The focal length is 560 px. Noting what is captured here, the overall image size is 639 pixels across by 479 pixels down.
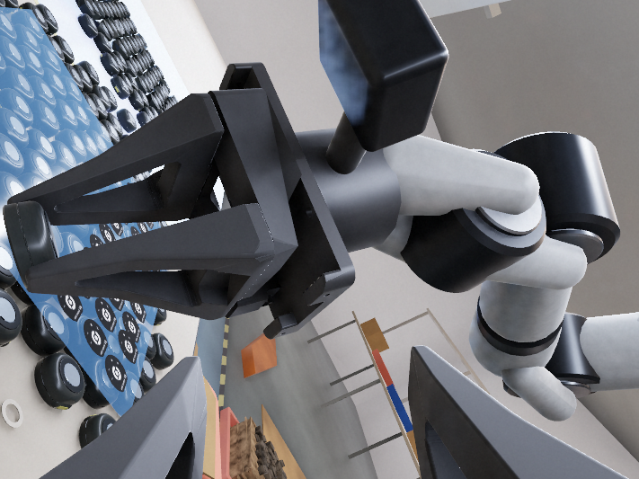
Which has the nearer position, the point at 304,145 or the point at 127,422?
the point at 127,422

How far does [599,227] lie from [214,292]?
0.191m

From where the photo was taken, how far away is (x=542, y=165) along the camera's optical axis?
0.289 metres

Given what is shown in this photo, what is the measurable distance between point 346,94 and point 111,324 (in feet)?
0.835

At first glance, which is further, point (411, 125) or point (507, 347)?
point (507, 347)

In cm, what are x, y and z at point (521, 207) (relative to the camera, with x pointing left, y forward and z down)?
(-8.9, 24.8, -1.4)

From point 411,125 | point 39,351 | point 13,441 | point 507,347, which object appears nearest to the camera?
point 411,125

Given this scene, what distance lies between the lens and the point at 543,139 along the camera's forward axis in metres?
0.296

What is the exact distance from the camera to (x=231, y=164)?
0.206m

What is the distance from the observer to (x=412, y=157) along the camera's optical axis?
0.239 meters

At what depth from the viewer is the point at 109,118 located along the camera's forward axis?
590mm

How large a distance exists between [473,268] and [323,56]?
0.128 meters

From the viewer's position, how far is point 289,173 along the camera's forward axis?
20.8 centimetres

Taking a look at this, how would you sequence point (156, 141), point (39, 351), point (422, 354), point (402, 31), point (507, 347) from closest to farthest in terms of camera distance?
point (422, 354)
point (402, 31)
point (156, 141)
point (39, 351)
point (507, 347)

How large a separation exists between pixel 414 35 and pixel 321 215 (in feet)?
0.250

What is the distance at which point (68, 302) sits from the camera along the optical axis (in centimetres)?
31.8

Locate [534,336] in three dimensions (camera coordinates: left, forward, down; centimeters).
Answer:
(-15.6, 40.9, 7.0)

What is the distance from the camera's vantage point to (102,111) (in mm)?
570

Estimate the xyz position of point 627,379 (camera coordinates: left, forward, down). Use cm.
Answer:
(-27.0, 49.7, 12.3)

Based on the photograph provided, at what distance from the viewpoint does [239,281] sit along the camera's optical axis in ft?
0.679

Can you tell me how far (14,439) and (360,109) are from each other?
0.218 meters

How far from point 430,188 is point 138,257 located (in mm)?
125
